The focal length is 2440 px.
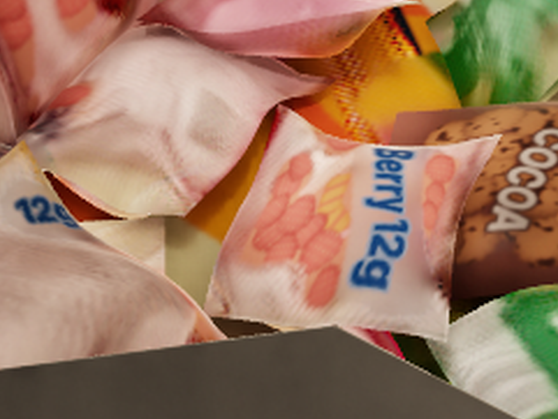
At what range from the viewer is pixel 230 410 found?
1.547 ft

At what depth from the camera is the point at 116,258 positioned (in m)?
0.761

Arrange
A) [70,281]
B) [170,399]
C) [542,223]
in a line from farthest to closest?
1. [542,223]
2. [70,281]
3. [170,399]

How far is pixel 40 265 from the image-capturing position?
75.3 centimetres

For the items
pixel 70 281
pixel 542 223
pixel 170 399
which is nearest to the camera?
pixel 170 399

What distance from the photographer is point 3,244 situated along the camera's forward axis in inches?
30.02

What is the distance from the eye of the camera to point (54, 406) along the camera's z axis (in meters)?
0.471

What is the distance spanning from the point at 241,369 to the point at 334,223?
32.6 cm

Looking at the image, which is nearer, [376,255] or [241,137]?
[376,255]

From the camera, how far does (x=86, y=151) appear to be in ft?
2.738

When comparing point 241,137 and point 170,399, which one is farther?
point 241,137

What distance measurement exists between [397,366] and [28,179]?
0.320m

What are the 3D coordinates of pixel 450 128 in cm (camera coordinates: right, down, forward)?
(6.0, -2.8, 85.1)

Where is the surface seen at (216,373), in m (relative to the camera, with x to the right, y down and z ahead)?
(-0.012, 0.032, 0.478)

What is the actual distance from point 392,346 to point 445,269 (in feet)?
0.104

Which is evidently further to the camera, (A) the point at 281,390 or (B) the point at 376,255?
(B) the point at 376,255

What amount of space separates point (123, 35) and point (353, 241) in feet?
0.454

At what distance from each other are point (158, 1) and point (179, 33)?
2.1 centimetres

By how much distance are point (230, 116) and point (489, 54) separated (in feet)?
0.326

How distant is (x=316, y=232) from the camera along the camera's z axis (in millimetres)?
802

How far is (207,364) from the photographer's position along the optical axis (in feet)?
1.574

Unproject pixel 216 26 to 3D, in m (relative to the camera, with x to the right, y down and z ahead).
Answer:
(-0.022, -0.064, 0.854)

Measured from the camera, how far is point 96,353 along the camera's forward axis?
0.731 m
